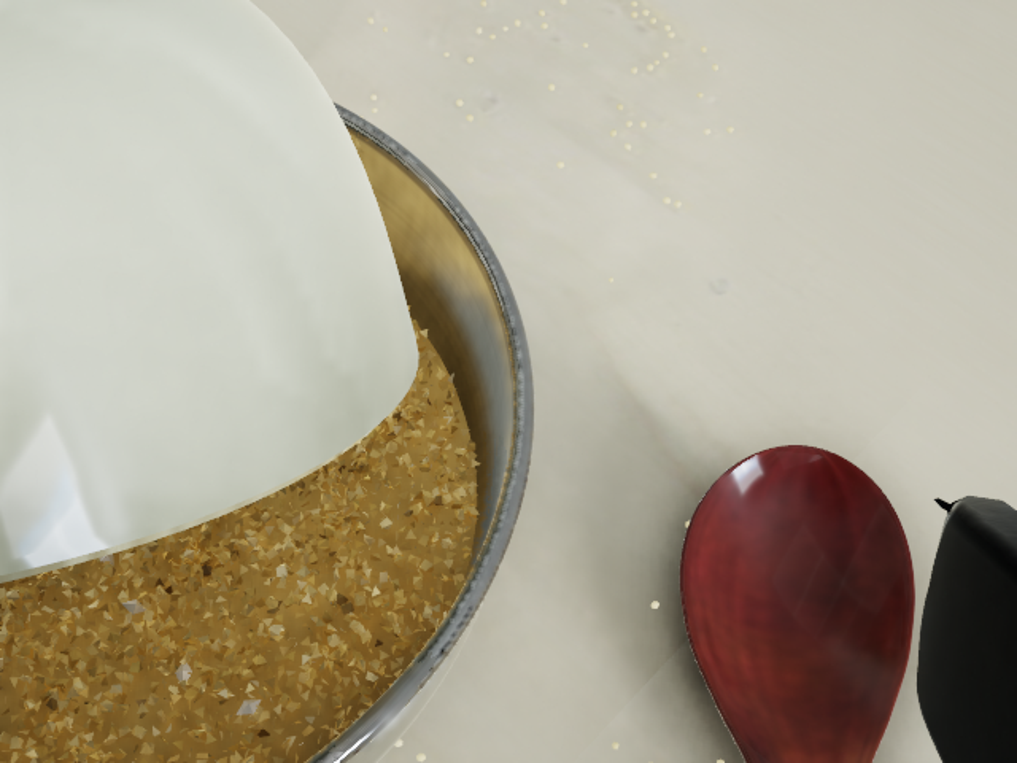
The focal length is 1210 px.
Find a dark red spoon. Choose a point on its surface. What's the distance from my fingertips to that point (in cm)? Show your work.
Where the fingertips would meet: pixel (455, 577), depth ≈ 12.6 cm
Dark red spoon: pixel (806, 644), depth ≈ 21.9 cm
Forward = object depth − fingertip depth = 21.9 − 12.6 = 9.3 cm
Right of the fingertips ≈ 5.9 cm
Down from the fingertips ≈ 2.7 cm
Total distance = √(forward² + right² + down²) = √(9.3² + 5.9² + 2.7²) = 11.3 cm
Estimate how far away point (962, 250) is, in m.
0.286
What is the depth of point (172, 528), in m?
0.107
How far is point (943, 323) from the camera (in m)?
0.272
